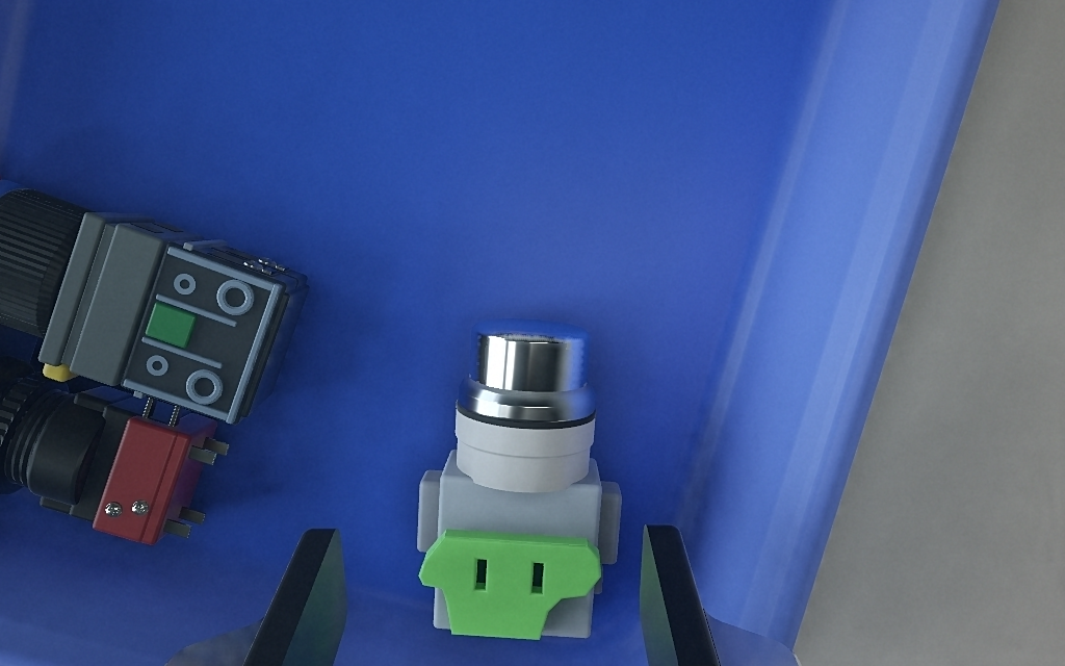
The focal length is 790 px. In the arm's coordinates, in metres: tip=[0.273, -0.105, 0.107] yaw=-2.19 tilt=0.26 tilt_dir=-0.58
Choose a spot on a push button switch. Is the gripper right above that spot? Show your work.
Push button switch: pixel (172, 332)
Going straight down, the gripper lands at: (495, 541)
Error right in the image ≈ -0.065 m
Error up in the image ≈ 0.043 m
Image right, in the arm's axes = (cos(yaw), sin(yaw)) = (cos(-2.19), sin(-2.19)) = (-0.580, -0.814)
Image up, in the arm's axes = (-sin(yaw), cos(yaw)) = (0.814, -0.580)
Move = error right × image right + error up × image up = -0.065 × (-0.580, -0.814) + 0.043 × (0.814, -0.580) = (0.073, 0.028) m
New position = tip + move = (0.273, -0.105) + (0.073, 0.028) = (0.346, -0.077) m
Length of the move = √(0.073² + 0.028²) = 0.078 m
Lined up (within 0.02 m)? 0.078 ≥ 0.02, so no
